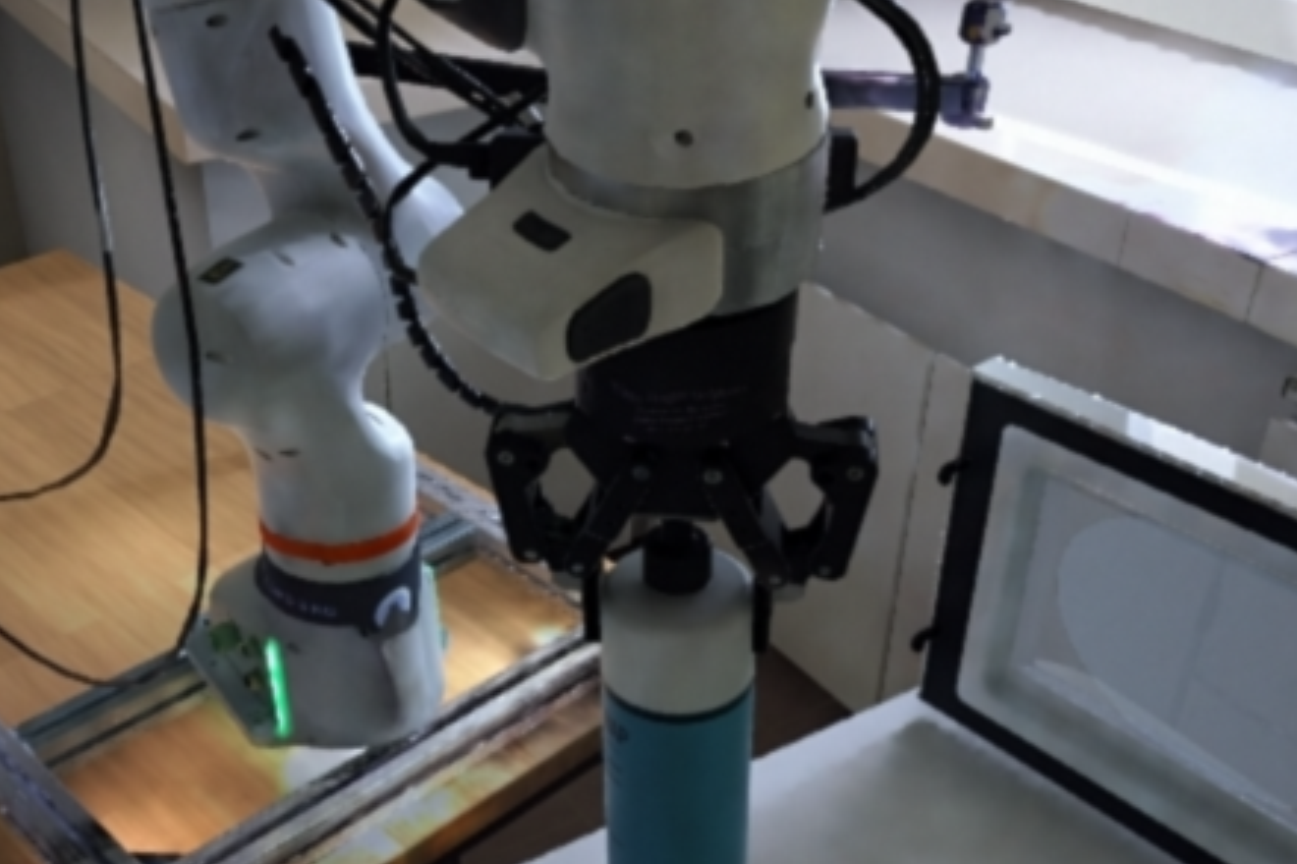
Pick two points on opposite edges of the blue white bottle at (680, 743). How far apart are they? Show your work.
Physical span ≈ 6.0 cm
Endpoints: (604, 743), (750, 743)
Span in the image = 750 - 604 = 146 px
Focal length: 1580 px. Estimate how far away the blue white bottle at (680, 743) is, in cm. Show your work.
Distance = focal length × physical span / span in the image = 1580 × 6.0 / 146 = 64.9 cm
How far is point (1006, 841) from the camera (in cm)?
113.1
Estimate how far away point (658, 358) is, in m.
0.506
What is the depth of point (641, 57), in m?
0.437
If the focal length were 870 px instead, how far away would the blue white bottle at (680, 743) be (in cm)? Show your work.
Distance = focal length × physical span / span in the image = 870 × 6.0 / 146 = 35.8 cm
